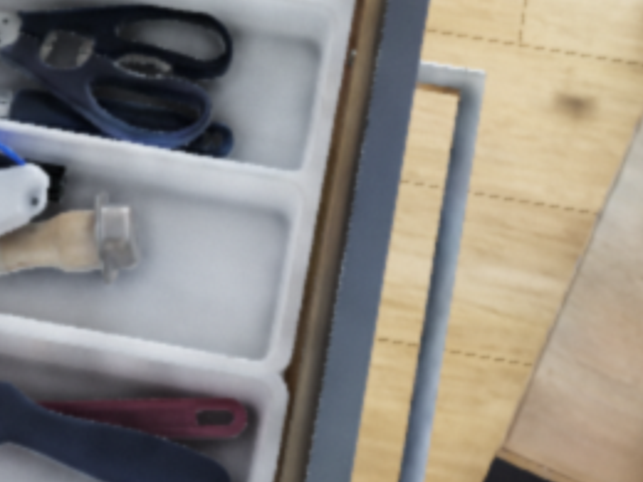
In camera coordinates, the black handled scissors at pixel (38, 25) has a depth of 113.7 centimetres.
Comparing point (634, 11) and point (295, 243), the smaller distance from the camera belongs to point (295, 243).
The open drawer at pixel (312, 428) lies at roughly 101.9 centimetres from the camera.
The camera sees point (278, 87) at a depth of 114.8 centimetres.
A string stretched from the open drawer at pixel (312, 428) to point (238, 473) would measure 9.4 centimetres.
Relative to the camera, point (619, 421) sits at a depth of 115.6 centimetres.
